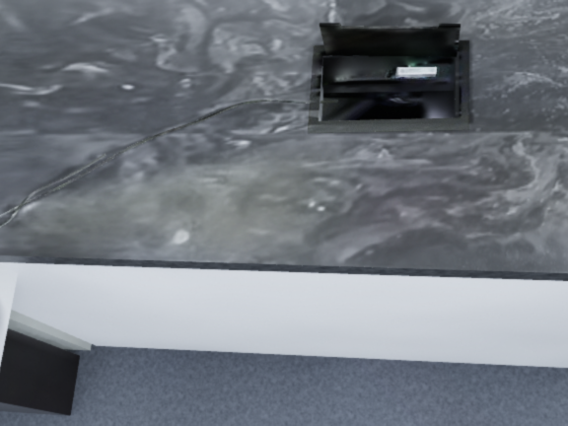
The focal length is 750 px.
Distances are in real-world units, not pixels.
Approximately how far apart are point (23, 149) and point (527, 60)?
0.750 meters

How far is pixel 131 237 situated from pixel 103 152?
145 millimetres

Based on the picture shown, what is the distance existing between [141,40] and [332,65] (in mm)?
305

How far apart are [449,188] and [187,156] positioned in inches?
14.68

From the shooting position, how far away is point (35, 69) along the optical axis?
46.26 inches

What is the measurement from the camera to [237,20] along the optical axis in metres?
1.147

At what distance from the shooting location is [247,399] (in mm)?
1927

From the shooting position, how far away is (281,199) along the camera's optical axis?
1.036m

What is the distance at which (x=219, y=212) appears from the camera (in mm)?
1044

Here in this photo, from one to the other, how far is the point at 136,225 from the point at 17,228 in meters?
0.182

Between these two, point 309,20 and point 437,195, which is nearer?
point 437,195

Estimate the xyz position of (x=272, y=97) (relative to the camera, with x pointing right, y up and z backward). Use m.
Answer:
(-0.017, 0.170, -1.093)

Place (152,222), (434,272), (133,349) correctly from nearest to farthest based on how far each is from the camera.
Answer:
(434,272) < (152,222) < (133,349)

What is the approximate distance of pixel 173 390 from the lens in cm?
196.4

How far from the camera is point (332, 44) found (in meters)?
1.068

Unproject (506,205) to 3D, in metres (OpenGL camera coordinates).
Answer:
(0.292, 0.010, -0.984)

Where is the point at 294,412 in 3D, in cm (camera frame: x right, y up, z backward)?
(2.6, -50.8, -189.8)

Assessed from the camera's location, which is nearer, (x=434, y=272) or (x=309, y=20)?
(x=434, y=272)

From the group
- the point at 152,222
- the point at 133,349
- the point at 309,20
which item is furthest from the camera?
the point at 133,349

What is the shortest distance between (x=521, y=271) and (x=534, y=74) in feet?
0.934

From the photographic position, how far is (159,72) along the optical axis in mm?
1138

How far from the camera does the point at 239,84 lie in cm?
110.9

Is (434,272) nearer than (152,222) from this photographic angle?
Yes
